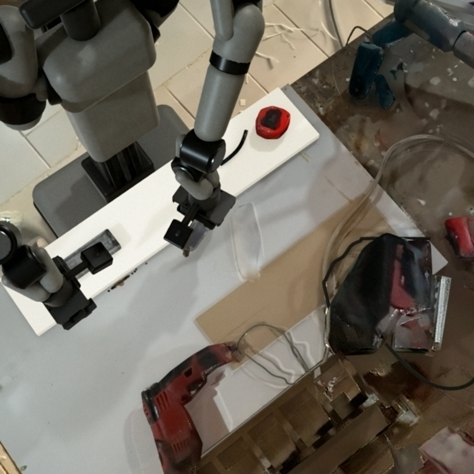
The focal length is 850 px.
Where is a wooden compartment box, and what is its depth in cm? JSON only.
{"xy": [289, 438], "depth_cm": 155.9}
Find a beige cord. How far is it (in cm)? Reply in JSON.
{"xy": [376, 181], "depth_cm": 171.0}
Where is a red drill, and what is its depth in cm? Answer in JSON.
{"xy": [181, 443], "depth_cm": 151.5}
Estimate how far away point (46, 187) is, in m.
2.334
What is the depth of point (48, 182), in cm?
234.1
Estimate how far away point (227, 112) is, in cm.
135.4
